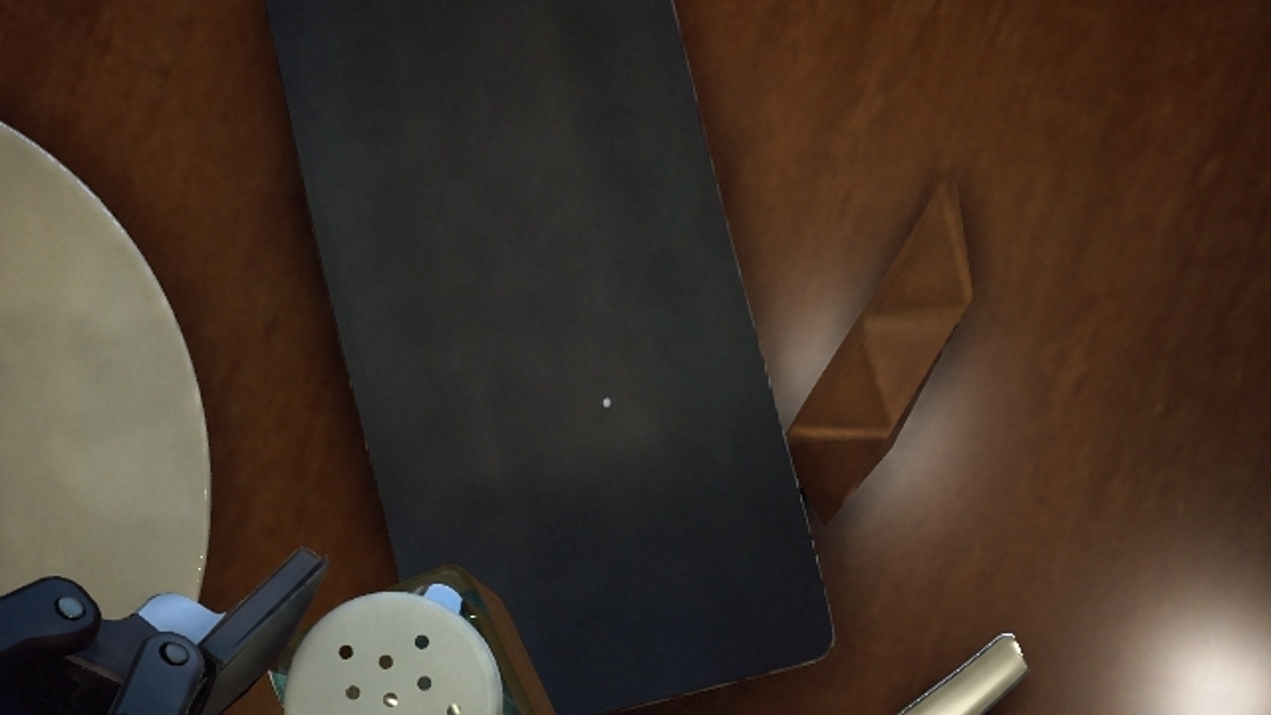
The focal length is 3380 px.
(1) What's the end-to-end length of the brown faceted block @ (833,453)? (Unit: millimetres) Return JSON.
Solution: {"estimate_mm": 75}
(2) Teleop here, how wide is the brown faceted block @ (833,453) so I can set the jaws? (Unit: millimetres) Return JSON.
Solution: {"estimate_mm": 23}
